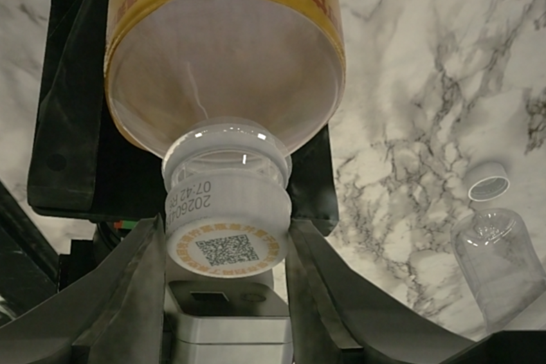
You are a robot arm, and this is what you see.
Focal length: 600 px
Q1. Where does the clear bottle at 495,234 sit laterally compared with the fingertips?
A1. right: 0.209 meters

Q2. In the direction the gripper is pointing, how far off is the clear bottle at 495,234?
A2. 0.182 meters

